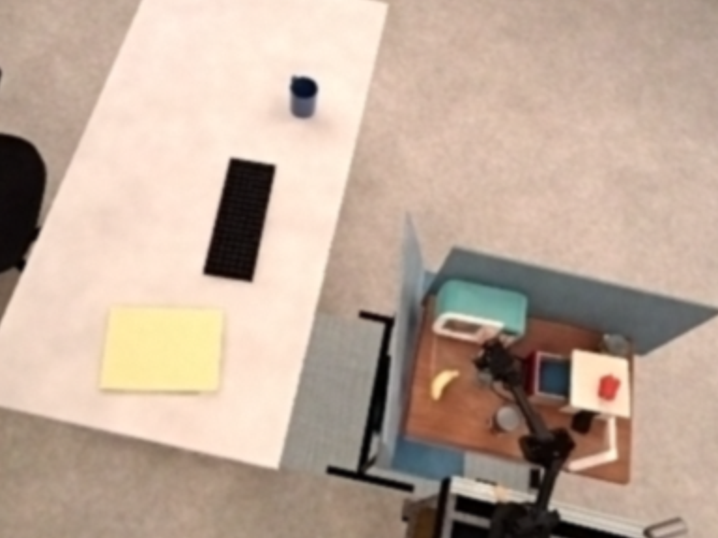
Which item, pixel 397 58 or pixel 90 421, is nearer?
pixel 90 421

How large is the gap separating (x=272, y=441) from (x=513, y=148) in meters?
1.832

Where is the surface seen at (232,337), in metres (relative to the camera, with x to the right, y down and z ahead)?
(-0.320, 0.172, 1.663)

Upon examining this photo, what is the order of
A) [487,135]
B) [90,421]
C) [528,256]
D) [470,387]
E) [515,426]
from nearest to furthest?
1. [90,421]
2. [515,426]
3. [470,387]
4. [528,256]
5. [487,135]

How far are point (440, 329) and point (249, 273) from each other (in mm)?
522

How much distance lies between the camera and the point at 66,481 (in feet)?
7.025

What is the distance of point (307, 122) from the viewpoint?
1.950 meters

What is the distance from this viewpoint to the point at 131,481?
2.166 m

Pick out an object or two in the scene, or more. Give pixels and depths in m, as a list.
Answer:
- computer keyboard (245, 234): 1.759 m
- cream wooden box (584, 398): 1.664 m

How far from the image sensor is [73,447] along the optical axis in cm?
218.6

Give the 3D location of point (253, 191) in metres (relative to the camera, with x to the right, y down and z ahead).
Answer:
(-0.292, -0.214, 1.823)

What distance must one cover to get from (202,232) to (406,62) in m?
1.621

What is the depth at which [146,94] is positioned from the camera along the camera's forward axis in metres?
1.924

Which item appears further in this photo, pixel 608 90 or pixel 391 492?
pixel 608 90

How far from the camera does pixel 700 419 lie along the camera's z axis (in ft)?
8.171

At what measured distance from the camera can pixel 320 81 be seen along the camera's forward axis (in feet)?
6.611

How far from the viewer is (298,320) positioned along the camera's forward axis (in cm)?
170.2

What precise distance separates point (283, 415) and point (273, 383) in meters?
0.082
